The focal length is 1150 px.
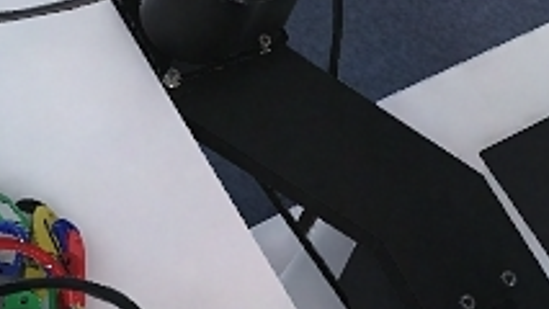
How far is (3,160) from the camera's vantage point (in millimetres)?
689

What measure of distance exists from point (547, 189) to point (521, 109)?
2.51 inches

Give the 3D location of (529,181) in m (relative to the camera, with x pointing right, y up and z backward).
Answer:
(0.174, -0.018, -0.791)

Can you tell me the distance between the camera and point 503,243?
2.481 ft

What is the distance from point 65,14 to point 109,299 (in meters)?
0.477

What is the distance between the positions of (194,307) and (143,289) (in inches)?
1.27

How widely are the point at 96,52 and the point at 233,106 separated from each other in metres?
0.095

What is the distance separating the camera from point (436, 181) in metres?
0.764

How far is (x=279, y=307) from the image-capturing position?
69.3 cm

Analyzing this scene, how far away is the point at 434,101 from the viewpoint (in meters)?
0.805

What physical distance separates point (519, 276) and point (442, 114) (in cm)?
12.6

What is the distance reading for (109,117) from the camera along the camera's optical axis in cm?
72.0

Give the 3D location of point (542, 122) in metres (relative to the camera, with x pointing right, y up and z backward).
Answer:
(0.189, 0.023, -0.815)

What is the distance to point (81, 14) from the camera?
2.450 ft

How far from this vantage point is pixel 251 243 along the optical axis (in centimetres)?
70.6

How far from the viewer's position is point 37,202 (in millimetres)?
679

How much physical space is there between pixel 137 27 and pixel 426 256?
0.778 feet

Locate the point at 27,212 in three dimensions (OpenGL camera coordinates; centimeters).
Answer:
(-14.5, -3.4, -67.0)
